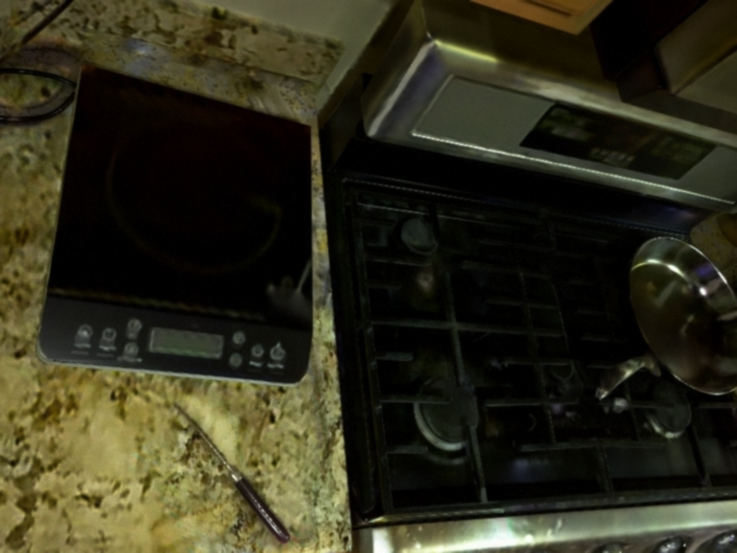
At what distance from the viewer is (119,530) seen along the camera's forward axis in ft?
2.347

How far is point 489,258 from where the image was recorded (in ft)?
3.702

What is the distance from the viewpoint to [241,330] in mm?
796

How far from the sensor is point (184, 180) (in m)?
0.834

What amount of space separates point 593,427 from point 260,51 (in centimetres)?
73.7

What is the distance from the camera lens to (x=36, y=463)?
706mm

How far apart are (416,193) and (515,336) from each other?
0.266m

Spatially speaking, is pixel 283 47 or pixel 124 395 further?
pixel 283 47

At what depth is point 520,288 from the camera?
3.482ft

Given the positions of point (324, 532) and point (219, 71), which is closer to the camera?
point (324, 532)

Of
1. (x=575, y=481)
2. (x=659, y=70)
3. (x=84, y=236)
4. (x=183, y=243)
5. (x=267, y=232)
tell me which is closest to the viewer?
(x=659, y=70)

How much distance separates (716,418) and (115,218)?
3.369ft

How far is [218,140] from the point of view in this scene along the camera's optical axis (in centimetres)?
87.7

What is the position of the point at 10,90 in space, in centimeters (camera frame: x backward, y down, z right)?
(-84.7, -22.1, -42.7)

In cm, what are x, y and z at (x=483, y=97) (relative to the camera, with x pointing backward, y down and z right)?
(-87.7, -22.1, 14.1)

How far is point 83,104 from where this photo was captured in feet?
2.661

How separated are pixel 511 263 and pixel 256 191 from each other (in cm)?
42.3

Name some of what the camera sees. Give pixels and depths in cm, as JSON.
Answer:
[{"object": "paring knife", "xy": [237, 480], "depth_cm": 77.2}, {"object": "black induction cooktop", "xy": [149, 193], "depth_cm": 80.6}, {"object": "stove", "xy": [378, 429], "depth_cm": 86.1}, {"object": "metal pan", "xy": [679, 279], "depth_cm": 124.5}]
